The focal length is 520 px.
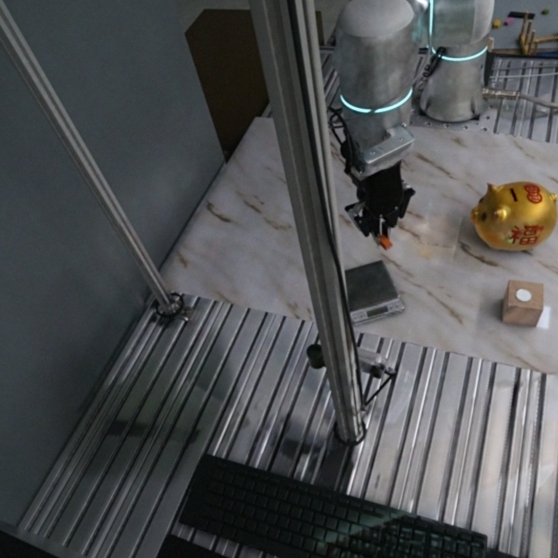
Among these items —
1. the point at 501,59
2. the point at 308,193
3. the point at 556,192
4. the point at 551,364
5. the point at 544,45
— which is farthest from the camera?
the point at 544,45

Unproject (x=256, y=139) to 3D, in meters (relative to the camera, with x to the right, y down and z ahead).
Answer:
(-0.062, -0.377, 1.411)

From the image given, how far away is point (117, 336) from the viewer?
108.8cm

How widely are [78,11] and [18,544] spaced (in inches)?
30.42

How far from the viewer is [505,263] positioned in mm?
1037

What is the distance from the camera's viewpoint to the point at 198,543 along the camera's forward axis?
0.821 meters

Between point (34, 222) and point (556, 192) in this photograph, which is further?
point (556, 192)

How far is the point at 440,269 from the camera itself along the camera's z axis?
3.460 ft

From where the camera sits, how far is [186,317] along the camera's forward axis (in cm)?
108.7

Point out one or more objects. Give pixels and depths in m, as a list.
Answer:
- wooden cube (524, 310): 0.913 m
- golden piggy bank (497, 218): 0.982 m
- wooden rack (525, 40): 1.580 m
- keyboard (388, 538): 0.760 m

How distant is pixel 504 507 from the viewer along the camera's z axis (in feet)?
2.552

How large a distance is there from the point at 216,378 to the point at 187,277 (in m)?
0.260

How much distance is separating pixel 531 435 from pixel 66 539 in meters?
0.780

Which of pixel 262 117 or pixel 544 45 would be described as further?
pixel 544 45

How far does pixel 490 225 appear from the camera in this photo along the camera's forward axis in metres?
1.002

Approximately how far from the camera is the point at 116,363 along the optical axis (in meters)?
1.052

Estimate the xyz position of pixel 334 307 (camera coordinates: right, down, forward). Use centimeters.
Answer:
(5.8, 2.9, 54.2)

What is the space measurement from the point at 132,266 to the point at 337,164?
55.9 centimetres
